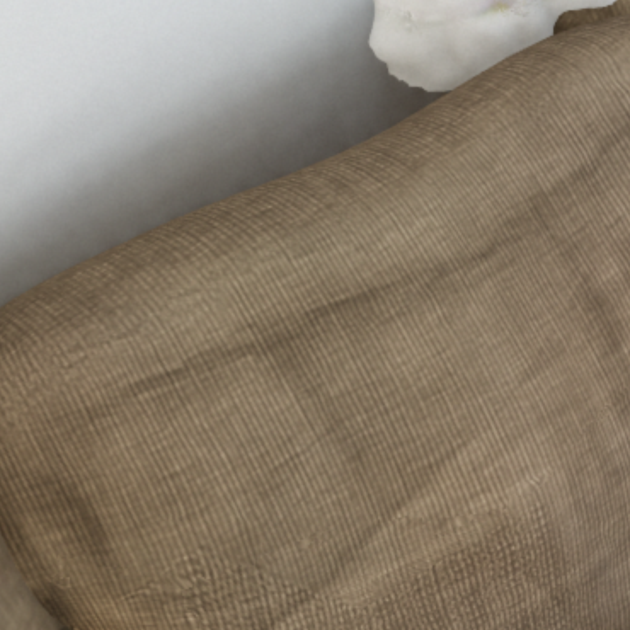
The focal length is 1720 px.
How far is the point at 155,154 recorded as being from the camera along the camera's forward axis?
111.5 cm

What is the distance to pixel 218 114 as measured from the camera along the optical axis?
44.69 inches

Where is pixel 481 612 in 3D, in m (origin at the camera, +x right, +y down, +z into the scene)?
(0.097, 0.174, 0.999)

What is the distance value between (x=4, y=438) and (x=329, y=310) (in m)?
0.183

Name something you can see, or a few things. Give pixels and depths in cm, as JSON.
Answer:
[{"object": "white cloth", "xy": [453, 7], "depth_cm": 106.4}]

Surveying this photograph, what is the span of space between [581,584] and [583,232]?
0.215 m

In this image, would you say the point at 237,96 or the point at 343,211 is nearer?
the point at 343,211

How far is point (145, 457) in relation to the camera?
2.942 ft

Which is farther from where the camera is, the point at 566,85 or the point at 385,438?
the point at 566,85

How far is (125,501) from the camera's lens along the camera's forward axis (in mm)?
894

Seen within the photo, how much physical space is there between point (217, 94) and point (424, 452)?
0.300 meters

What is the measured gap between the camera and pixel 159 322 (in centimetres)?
91.4

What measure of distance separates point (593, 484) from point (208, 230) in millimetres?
266

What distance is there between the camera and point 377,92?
4.186ft

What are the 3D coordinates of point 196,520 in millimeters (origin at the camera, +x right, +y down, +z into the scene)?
(-62, 107, 899)

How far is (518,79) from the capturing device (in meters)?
1.009

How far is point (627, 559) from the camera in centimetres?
104.8
